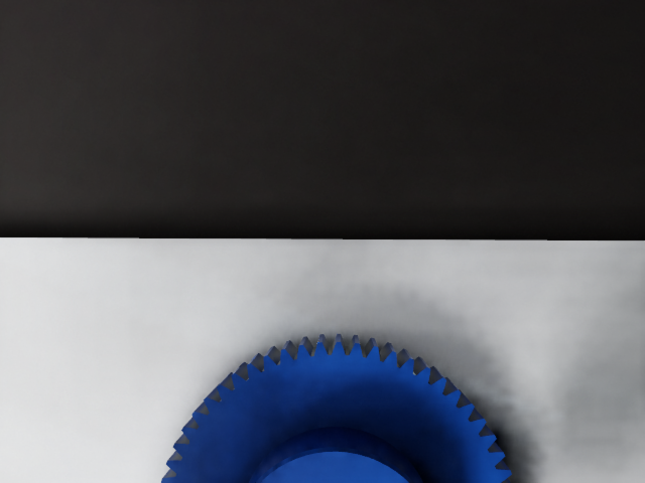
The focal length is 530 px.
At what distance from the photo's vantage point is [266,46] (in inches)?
4.37

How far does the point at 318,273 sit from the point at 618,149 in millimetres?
65

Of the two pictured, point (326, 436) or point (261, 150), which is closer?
point (326, 436)

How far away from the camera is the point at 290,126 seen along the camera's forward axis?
110 mm

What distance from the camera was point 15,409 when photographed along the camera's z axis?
10.4 cm

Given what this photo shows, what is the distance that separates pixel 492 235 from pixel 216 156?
0.059 metres

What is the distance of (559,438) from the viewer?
0.100 meters

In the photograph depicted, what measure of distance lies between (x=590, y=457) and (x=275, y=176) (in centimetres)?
8.1

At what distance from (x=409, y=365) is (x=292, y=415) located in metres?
0.022

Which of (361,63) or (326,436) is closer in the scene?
(326,436)

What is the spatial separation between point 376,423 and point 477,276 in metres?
0.033

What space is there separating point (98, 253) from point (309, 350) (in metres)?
0.046

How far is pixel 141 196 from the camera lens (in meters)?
0.111

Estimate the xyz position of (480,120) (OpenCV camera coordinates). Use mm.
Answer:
(32, -25, 109)

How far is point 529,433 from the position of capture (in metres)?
0.101

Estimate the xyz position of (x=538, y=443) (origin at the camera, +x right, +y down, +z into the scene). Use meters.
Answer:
(0.041, 0.038, 0.101)

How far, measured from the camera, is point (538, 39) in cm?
10.9

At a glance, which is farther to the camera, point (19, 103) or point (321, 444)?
point (19, 103)

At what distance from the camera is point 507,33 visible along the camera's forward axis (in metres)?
0.109

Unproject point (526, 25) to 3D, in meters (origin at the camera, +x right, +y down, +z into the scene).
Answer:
(0.042, -0.044, 0.109)

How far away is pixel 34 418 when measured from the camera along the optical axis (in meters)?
0.104
